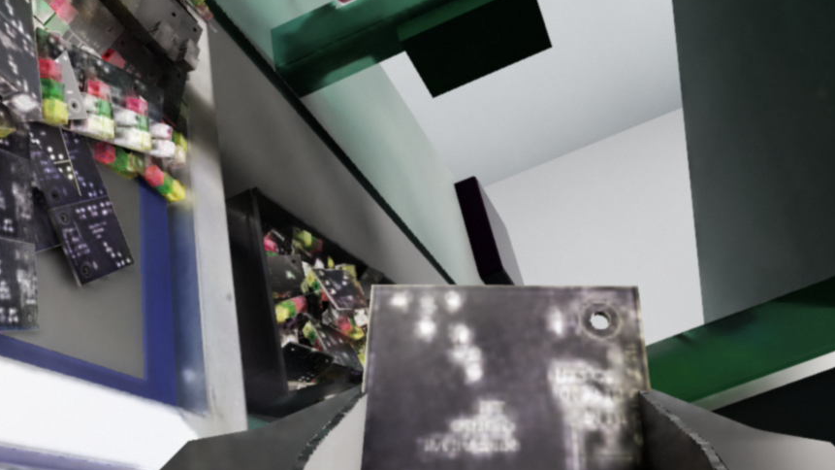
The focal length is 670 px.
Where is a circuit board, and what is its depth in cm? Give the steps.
Pixel: (322, 342)
Opposite edges: (306, 323), (360, 362)
Apparent span = √((360 - 306)² + (362 - 323)²) = 67 px
Physical span ≈ 4.6 cm
Depth = focal length · physical span / apparent span = 670 · 4.6 / 67 = 46.0 cm
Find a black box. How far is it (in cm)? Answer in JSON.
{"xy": [503, 266], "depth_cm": 131.6}
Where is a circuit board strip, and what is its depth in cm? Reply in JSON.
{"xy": [143, 131], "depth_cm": 35.2}
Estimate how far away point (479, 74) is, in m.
0.697
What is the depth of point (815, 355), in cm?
40.2
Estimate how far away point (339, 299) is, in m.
0.478
